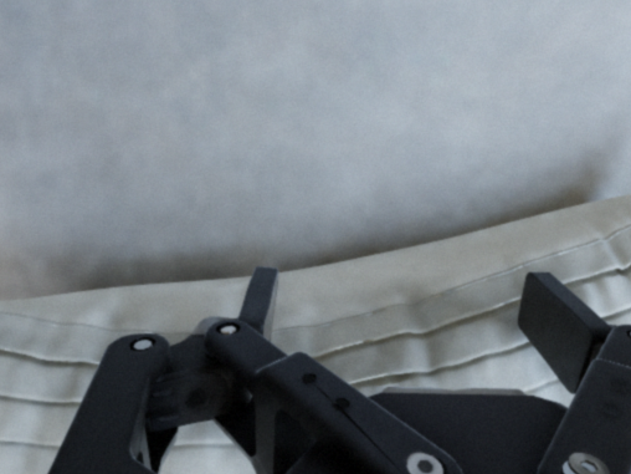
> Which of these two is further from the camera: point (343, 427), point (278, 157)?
Point (278, 157)
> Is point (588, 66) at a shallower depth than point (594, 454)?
Nope
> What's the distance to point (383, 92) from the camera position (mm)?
201 mm
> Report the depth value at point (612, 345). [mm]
109 mm
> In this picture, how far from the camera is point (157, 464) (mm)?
102 mm
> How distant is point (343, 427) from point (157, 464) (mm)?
50 mm
